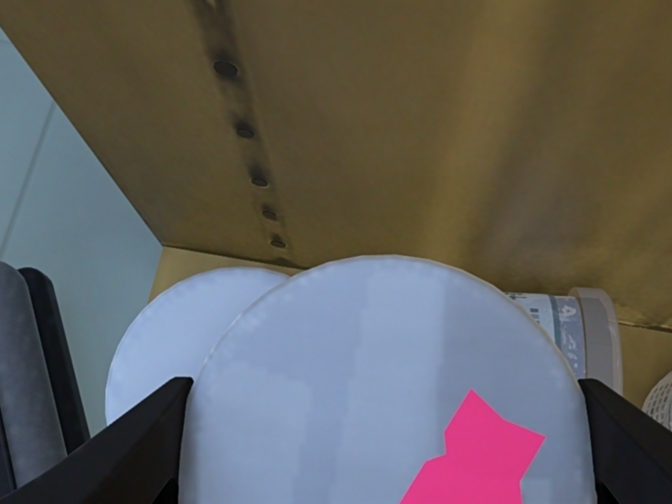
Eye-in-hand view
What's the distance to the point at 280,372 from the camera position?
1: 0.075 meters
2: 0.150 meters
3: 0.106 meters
3
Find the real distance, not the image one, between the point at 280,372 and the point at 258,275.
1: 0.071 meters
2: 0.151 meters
1
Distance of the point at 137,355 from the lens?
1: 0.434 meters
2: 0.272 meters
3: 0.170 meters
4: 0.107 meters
3
